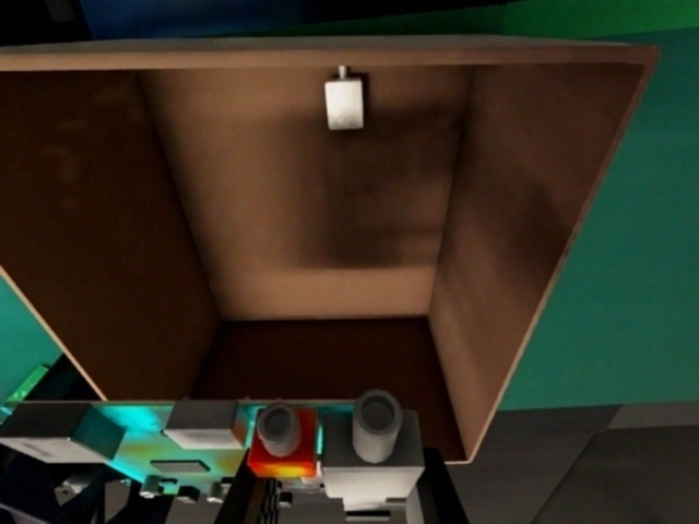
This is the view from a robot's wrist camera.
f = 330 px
checking depth order, the circuit board at x=375, y=447 or the spot at x=667, y=477 nearer the camera? The circuit board at x=375, y=447
Range to the spot at x=163, y=242? 0.190 meters
Tell me whether the spot at x=577, y=297 is closer to the camera than the spot at x=252, y=240. Yes or no? No
Depth of the spot at x=603, y=70 from the viewer? 0.083 meters
